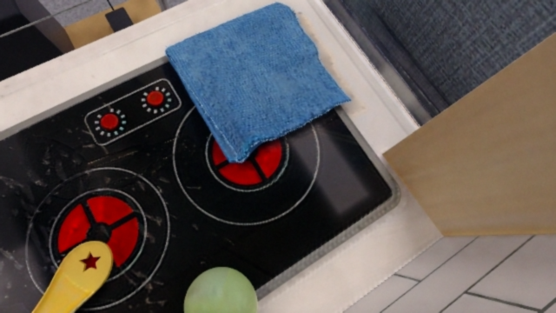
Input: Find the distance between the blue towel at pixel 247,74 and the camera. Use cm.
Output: 23 centimeters
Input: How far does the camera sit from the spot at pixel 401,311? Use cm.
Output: 15 centimeters
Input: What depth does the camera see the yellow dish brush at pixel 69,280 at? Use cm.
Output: 18 centimeters
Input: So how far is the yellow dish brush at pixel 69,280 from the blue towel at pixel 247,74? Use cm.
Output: 18 centimeters
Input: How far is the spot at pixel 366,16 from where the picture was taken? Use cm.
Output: 34 centimeters
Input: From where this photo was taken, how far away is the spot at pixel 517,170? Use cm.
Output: 13 centimeters
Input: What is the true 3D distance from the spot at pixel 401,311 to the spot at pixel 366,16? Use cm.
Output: 31 centimeters
